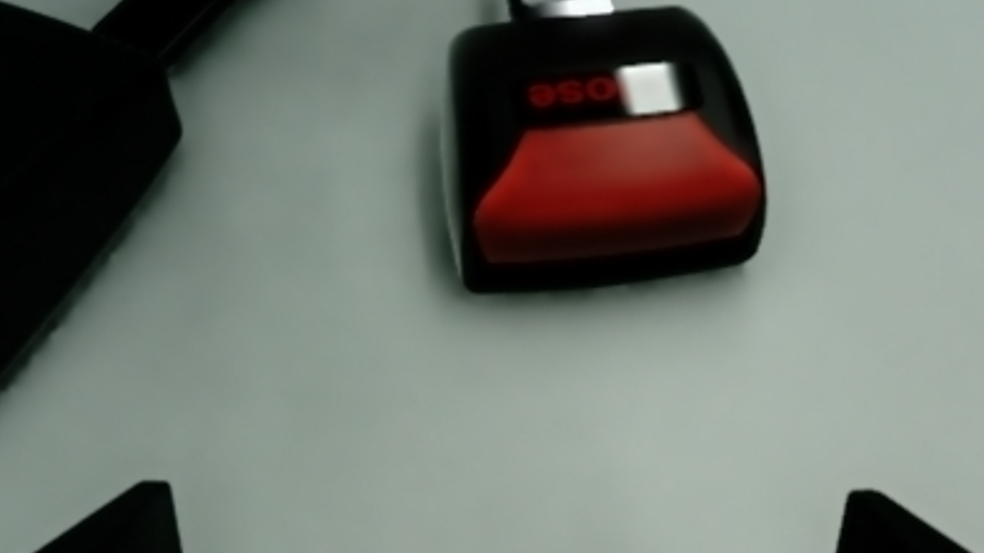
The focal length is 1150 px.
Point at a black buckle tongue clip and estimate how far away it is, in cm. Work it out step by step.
Pixel: (569, 133)
Endpoints: (440, 110), (740, 80)
Size in the image = sqrt((740 - 440)^2 + (110 - 80)^2) = 301 px
True size ≈ 4.9 cm
Depth = focal length * true size / size in the image = 1150 * 4.9 / 301 = 18.7 cm
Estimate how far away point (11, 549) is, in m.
0.173
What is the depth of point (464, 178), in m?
0.179
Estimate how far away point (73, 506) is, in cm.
17.7
